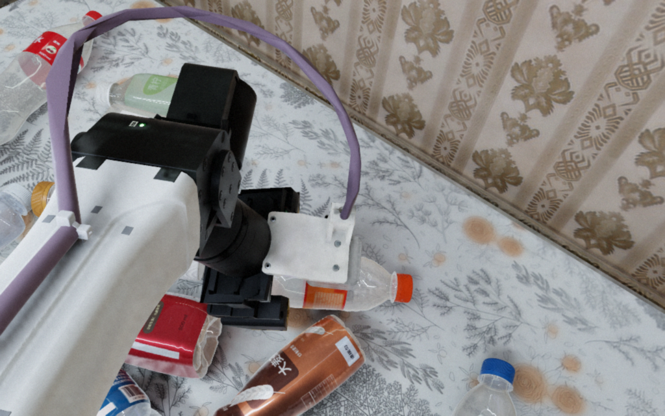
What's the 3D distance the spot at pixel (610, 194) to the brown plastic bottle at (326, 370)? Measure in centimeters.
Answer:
36.4 cm.
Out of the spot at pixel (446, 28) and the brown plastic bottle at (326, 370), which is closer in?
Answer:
The brown plastic bottle at (326, 370).
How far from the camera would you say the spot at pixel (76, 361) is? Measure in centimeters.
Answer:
17.8 cm.
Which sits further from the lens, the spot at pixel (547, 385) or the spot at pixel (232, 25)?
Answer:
The spot at pixel (547, 385).
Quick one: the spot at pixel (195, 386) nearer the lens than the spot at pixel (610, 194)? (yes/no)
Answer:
Yes.
